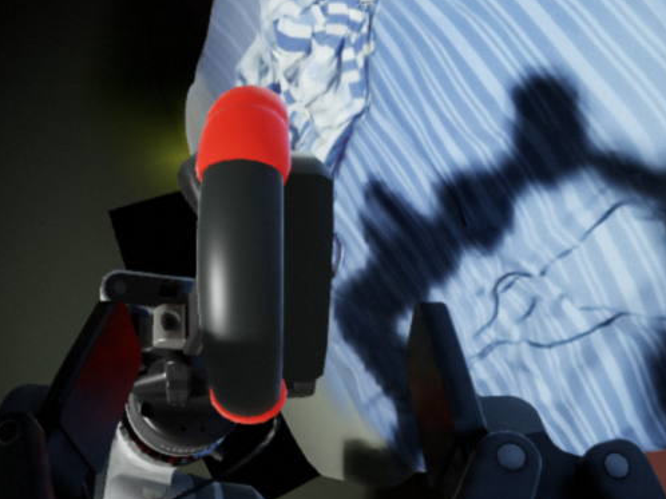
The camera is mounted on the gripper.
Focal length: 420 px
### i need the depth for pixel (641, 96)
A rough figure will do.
Its depth is about 27cm.

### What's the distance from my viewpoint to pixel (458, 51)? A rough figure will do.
Roughly 42cm.

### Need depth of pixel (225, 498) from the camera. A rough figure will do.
Its depth is about 31cm.

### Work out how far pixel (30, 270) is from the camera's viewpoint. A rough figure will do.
Maybe 128cm.

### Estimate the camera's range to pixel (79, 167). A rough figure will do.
Close to 153cm.

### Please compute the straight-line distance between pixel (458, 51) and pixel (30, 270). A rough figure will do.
157cm or so.

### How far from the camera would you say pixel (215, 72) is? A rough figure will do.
Close to 98cm.

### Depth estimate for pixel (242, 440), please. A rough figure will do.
The depth is 126cm.

